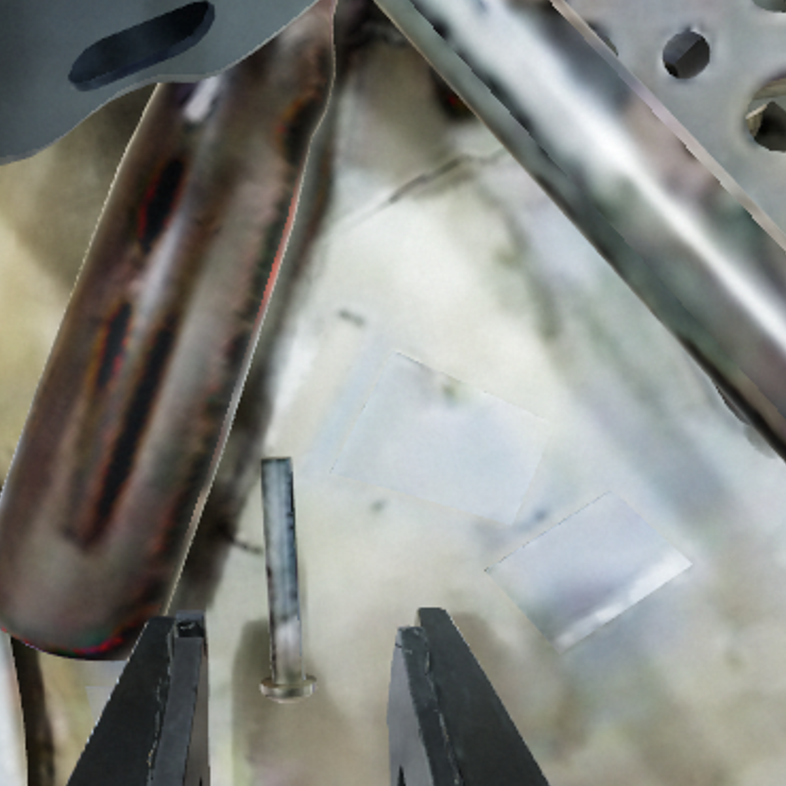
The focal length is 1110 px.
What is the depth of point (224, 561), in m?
0.13
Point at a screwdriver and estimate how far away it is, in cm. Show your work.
Position in the image: (198, 283)
Edge pixels: (76, 278), (258, 339)
Apparent span = sqrt((258 - 76)^2 + (339 - 278)^2) = 192 px
Real span: about 2.0 cm
Depth = focal length * real span / apparent span = 1110 * 2.0 / 192 = 11.6 cm
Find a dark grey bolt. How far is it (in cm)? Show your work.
Position in the image: (279, 472)
Edge pixels: (286, 457), (289, 702)
Apparent span = sqrt((289 - 286)^2 + (702 - 457)^2) = 245 px
Real span: about 2.8 cm
Depth = focal length * real span / apparent span = 1110 * 2.8 / 245 = 12.7 cm
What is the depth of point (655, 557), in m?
0.12
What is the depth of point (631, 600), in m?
0.12
